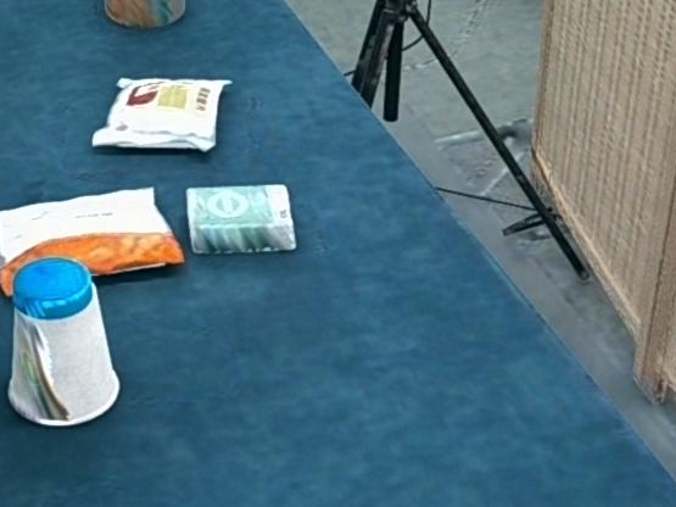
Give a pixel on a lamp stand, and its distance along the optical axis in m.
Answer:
[381, 33], 2.246 m

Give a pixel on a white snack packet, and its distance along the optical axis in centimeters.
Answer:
(182, 107), 141.7 centimeters

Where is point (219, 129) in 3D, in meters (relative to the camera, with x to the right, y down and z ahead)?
(-0.096, -0.100, 1.439)

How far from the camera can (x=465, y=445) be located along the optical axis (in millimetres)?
1139

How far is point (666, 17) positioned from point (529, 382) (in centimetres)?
105.4

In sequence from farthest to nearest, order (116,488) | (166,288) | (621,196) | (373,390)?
(621,196), (166,288), (373,390), (116,488)

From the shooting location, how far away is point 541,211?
2.46m

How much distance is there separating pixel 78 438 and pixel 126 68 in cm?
46.9

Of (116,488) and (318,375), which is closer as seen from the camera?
(116,488)

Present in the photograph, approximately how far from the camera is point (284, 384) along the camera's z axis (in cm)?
118.3

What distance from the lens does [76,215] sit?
1.29 m

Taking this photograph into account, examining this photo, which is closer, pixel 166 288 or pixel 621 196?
pixel 166 288

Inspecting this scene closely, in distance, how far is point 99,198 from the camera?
1.33 metres

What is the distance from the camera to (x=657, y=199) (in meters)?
2.23

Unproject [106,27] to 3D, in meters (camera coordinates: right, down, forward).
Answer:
(-0.204, -0.199, 1.570)

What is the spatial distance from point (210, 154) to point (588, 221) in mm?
1168

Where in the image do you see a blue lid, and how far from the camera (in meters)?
(56, 295), 1.100 meters

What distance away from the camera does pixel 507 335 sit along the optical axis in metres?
1.23

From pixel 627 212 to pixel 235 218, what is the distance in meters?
1.14

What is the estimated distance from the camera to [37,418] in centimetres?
114.2
